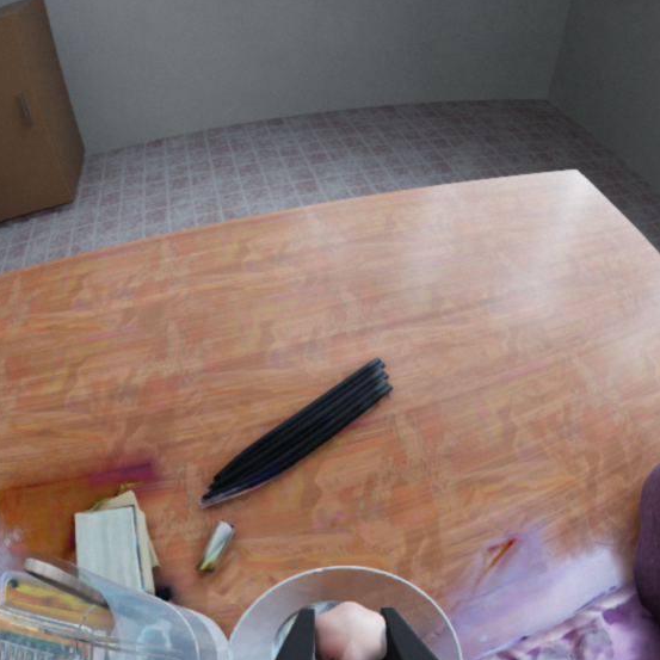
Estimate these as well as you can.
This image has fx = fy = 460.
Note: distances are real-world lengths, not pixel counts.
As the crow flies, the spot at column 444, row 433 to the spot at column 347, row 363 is 9 cm.
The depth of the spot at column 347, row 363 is 35 cm.
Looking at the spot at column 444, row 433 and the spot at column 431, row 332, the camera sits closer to the spot at column 444, row 433.
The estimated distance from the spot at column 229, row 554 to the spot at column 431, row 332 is 23 cm.
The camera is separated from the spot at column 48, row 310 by 37 cm.
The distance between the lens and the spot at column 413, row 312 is 38 cm.
